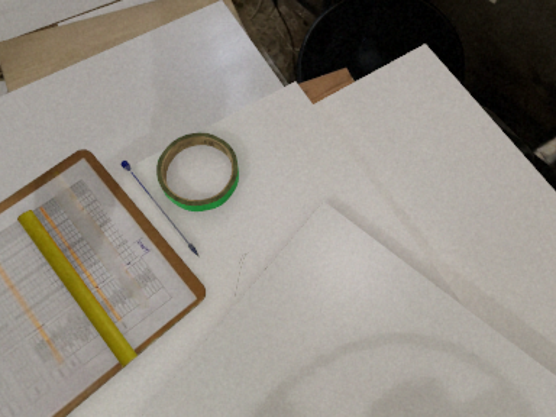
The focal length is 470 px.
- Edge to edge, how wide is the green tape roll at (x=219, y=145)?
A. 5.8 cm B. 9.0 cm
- B
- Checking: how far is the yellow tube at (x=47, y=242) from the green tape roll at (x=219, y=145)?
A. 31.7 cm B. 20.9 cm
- B
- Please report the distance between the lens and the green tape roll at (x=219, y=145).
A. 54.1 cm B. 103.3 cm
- A
